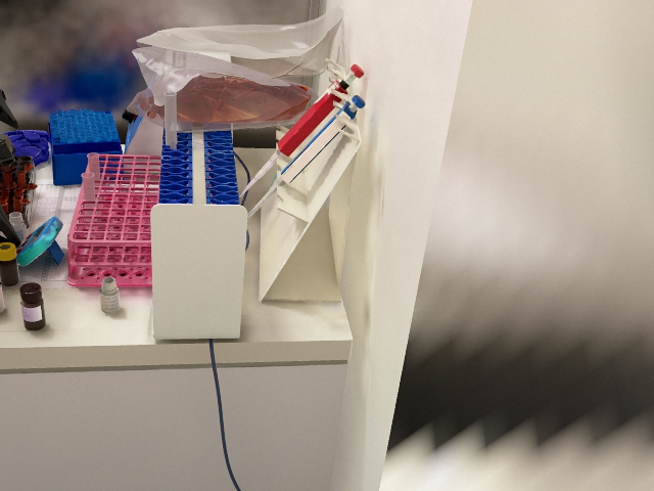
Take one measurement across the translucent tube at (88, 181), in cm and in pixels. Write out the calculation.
Physical size ≈ 3.7 cm
Endpoints: (88, 172), (89, 200)
Apparent size = √((89 − 88)² + (200 − 172)²) = 28 px
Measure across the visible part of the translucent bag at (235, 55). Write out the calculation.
Physical size ≈ 27.0 cm
Endpoints: (141, 71), (335, 40)
Apparent size = √((335 − 141)² + (71 − 40)²) = 196 px
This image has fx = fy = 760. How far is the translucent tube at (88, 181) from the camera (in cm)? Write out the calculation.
Depth = focal length × physical size / apparent size = 760 × 3.7 / 28 = 100.4 cm
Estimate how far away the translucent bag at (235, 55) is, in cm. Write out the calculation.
Depth = focal length × physical size / apparent size = 760 × 27.0 / 196 = 104.7 cm
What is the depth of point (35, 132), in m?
1.228
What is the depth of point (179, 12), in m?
1.264
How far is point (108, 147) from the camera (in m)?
1.166
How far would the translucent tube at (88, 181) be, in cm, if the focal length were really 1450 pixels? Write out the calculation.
Depth = focal length × physical size / apparent size = 1450 × 3.7 / 28 = 191.6 cm
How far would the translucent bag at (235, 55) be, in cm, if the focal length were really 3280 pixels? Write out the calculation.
Depth = focal length × physical size / apparent size = 3280 × 27.0 / 196 = 451.8 cm
